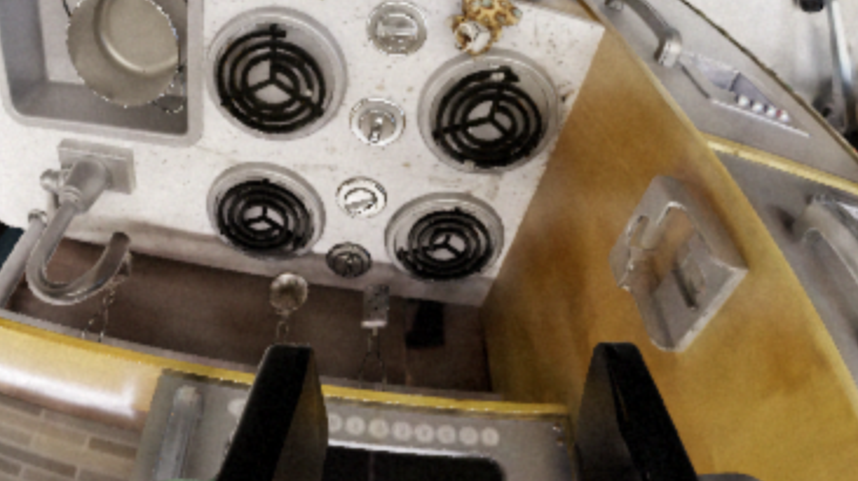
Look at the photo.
Question: What's the remaining forward stroke to point <387, 73>?
Answer: Close to 414 millimetres.

Question: Estimate how far point <387, 73> sits to the left or right of the gripper tips.
Answer: 50 millimetres to the left, roughly.

